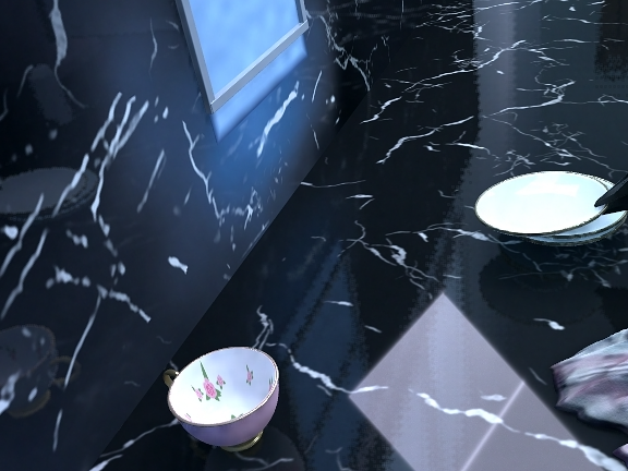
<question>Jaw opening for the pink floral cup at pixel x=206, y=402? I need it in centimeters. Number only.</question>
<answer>8.9</answer>
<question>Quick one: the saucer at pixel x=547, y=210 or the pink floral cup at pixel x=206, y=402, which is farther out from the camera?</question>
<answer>saucer</answer>
